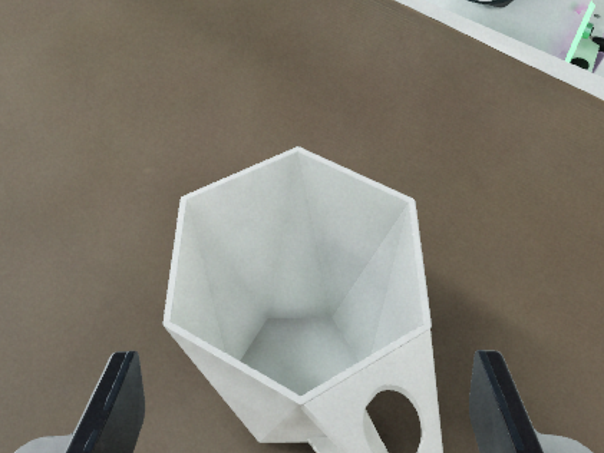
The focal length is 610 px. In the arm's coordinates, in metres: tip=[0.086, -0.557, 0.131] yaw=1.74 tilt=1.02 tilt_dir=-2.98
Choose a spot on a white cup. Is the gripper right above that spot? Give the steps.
White cup: at (270, 326)
Where the gripper would land: (302, 433)
Offset right in the picture ≈ -0.015 m
Offset up in the picture ≈ 0.048 m
Picture right, in the arm's axes = (cos(yaw), sin(yaw)) = (cos(1.74), sin(1.74)) = (-0.168, 0.986)
Picture up, in the arm's axes = (-sin(yaw), cos(yaw)) = (-0.986, -0.168)
Move = offset right * picture right + offset up * picture up = -0.015 * (-0.168, 0.986) + 0.048 * (-0.986, -0.168) = (-0.045, -0.023) m
Target = tip + move = (0.086, -0.557) + (-0.045, -0.023) = (0.041, -0.580) m
Length of the move = sqrt((-0.045)^2 + (-0.023)^2) = 0.051 m
Lined up (within 0.02 m)? 0.051 >= 0.02, so no
